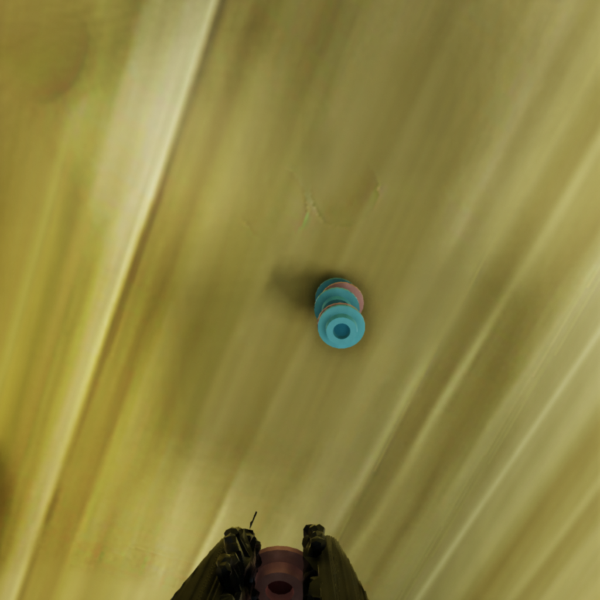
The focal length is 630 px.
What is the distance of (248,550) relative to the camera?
0.083m

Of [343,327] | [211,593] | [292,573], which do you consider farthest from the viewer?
[343,327]

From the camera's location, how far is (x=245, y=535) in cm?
8.4

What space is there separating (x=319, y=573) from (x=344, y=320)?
0.262 ft

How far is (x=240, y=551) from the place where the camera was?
79 mm

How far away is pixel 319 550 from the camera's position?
0.082m

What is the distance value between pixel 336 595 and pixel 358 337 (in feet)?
0.286

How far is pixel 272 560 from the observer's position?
92mm

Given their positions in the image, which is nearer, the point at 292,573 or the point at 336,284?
the point at 292,573

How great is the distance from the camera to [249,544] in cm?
8.5

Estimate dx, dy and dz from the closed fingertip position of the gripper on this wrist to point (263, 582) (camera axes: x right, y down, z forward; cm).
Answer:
(-0.2, 0.2, -0.3)

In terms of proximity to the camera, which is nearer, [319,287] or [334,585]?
[334,585]

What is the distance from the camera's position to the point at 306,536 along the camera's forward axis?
8.7cm

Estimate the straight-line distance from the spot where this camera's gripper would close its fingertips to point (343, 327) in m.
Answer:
0.069

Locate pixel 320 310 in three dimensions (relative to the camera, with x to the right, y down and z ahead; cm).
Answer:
(0.5, 0.3, 16.1)

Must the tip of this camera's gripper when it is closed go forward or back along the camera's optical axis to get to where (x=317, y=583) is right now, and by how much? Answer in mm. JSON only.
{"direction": "back", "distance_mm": 20}

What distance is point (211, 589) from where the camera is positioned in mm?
72

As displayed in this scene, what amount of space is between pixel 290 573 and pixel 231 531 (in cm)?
1.6

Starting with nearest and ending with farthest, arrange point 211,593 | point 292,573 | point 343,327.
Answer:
point 211,593
point 292,573
point 343,327

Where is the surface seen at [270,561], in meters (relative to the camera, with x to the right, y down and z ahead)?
(-0.004, 0.038, 0.092)

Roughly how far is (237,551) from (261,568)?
0.054 feet

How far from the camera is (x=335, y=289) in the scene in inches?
6.24

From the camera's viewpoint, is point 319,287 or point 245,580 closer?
point 245,580

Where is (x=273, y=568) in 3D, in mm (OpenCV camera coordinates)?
(-4, 39, 91)
